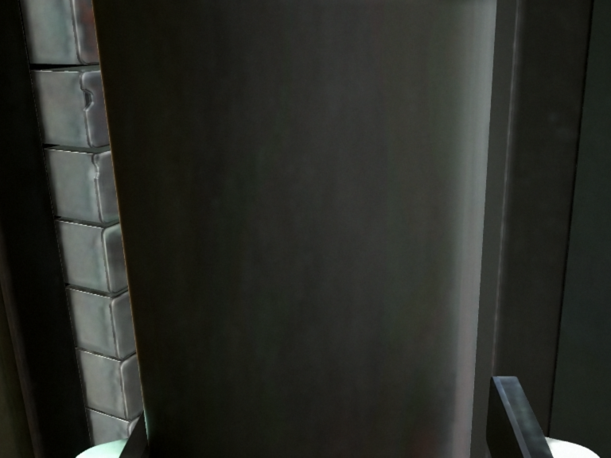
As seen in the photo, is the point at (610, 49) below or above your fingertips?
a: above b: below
a
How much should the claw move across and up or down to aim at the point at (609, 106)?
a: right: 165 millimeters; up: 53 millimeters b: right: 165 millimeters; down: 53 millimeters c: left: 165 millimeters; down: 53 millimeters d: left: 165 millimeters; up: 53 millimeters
a
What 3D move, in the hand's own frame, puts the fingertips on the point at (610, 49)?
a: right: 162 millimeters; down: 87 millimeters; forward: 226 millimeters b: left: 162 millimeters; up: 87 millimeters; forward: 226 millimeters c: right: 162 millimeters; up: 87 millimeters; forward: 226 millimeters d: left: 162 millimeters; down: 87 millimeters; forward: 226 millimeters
c
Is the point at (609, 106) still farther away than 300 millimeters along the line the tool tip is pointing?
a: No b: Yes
a
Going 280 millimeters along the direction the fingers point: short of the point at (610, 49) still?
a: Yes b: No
b
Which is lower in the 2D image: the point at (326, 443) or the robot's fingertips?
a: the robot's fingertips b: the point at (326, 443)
b
